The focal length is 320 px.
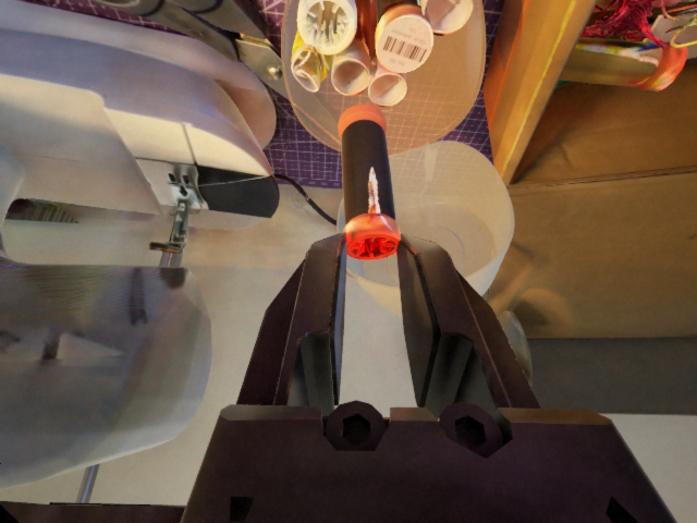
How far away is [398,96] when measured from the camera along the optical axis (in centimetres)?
12.8

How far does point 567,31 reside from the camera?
0.095 metres

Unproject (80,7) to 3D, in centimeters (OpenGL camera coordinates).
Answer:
(-12.5, 11.9, -15.0)

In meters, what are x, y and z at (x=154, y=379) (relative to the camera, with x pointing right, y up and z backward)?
(-0.065, -0.040, -0.108)

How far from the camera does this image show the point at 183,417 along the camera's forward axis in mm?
149

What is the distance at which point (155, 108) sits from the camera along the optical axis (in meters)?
0.132

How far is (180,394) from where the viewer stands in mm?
134

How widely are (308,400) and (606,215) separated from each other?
0.602 feet

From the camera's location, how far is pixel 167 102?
0.135m

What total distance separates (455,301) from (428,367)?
0.014 meters

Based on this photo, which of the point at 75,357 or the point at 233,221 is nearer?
the point at 75,357

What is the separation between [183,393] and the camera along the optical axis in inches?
5.44

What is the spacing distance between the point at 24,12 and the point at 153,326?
0.162 meters

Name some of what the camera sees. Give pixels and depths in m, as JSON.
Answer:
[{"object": "black thread spool", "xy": [361, 161], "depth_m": 0.108}]

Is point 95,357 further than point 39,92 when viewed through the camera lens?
No

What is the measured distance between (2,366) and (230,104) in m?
0.137

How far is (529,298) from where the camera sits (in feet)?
0.678

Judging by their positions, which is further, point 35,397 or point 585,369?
point 585,369
